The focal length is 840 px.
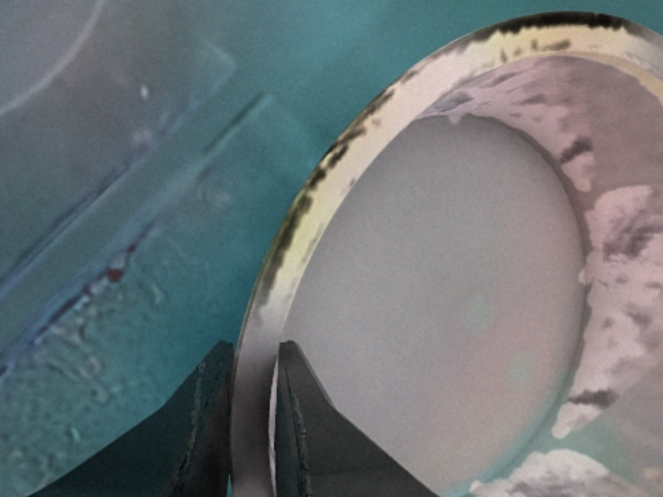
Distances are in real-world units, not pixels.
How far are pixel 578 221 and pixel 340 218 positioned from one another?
72 mm

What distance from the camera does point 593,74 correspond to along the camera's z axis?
0.168m

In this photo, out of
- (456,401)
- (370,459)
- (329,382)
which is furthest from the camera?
(456,401)

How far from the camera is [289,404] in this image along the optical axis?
4.34 inches

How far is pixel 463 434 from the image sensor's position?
210 millimetres

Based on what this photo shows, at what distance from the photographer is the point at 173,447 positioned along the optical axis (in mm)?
93

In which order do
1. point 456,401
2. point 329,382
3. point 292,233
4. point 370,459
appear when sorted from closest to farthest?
point 370,459
point 292,233
point 329,382
point 456,401

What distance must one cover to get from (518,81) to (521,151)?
37 millimetres

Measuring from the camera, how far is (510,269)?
20.7 centimetres

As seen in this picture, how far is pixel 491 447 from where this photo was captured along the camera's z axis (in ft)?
0.708

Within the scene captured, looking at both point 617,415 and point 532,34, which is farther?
point 617,415

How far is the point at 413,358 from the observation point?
196 millimetres

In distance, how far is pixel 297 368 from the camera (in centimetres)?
12.6

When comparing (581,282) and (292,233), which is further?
(581,282)

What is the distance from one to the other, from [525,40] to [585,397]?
10.9 centimetres

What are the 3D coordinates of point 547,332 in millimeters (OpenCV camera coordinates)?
(56, 22, 218)

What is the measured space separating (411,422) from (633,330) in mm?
63

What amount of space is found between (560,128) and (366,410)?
0.257 feet

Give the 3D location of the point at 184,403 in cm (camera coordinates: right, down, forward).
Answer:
(-1.9, 2.0, 10.9)

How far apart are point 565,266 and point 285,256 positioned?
10.8cm

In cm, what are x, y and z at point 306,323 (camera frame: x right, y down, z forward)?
(-0.5, 1.6, 17.8)

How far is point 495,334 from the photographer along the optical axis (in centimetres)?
20.8

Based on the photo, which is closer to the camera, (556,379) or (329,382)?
(329,382)
